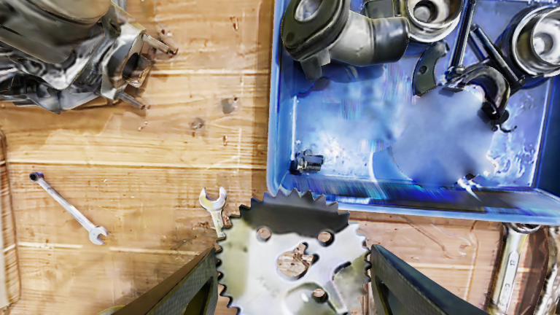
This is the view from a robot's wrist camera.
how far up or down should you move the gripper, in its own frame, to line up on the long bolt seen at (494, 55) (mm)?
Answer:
105 mm up
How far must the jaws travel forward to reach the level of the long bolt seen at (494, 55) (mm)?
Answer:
129 mm
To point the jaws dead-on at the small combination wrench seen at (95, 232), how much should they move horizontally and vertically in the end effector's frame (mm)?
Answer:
214 mm to the left / 74 mm down
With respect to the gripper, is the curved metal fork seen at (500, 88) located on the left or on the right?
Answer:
right
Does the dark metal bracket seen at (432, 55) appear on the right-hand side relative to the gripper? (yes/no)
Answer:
yes
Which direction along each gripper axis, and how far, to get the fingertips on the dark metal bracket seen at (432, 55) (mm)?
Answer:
131 mm to the right / 106 mm up / 134 mm forward
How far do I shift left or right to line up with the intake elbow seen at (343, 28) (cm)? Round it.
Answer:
4 cm to the right
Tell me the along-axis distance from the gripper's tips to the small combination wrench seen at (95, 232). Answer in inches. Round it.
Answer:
4 in
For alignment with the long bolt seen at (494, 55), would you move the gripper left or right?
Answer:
right
